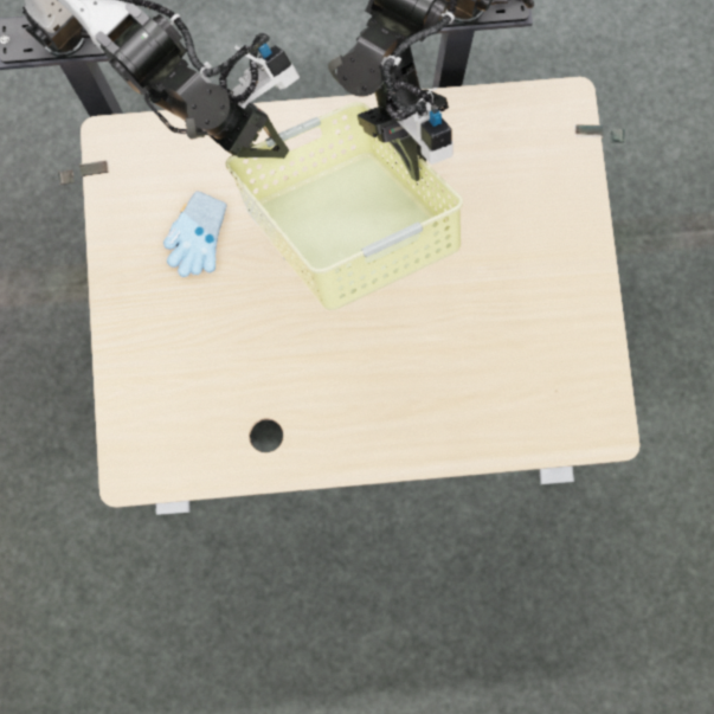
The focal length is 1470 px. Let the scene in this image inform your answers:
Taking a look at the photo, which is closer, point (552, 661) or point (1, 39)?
point (1, 39)

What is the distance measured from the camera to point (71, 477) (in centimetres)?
279.3

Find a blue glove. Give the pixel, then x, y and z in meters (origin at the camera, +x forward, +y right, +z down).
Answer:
[198,245], at (2.209, -0.239, -0.168)

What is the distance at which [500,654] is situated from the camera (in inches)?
108.25

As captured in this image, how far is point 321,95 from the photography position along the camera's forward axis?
2.901 m

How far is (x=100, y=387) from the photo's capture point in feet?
7.194

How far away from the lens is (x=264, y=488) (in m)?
2.173

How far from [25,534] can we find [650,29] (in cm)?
157.0

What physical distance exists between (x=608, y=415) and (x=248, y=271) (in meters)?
0.579

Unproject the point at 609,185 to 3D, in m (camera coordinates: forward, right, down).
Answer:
(2.877, 0.497, -0.338)

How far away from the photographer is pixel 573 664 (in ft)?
9.014

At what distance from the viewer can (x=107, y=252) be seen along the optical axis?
2.222 metres

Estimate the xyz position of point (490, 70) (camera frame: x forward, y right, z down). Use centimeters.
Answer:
(291.0, 26.8, -57.3)

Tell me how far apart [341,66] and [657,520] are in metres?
1.375

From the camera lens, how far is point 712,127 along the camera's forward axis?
289.5 centimetres

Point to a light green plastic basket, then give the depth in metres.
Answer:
(353, 208), 1.931 metres

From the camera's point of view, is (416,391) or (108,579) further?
(108,579)

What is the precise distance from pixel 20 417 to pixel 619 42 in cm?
138.9
